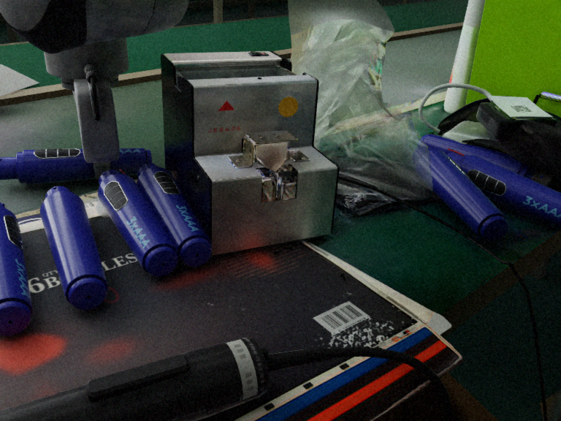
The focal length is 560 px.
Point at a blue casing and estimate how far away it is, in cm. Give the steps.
Location: (58, 210)
Opposite edges: (52, 254), (94, 241)
Size in pixels = √((94 − 52)² + (254 − 241)²) = 44 px
True size ≈ 3.6 cm
Distance from the camera = focal length × true size ÷ size in pixels = 560 × 3.6 ÷ 44 = 45.8 cm
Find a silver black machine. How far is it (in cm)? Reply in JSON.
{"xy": [248, 142], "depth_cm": 50.6}
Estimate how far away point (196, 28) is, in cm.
155.1
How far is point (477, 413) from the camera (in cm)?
88.5
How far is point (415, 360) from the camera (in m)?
0.38
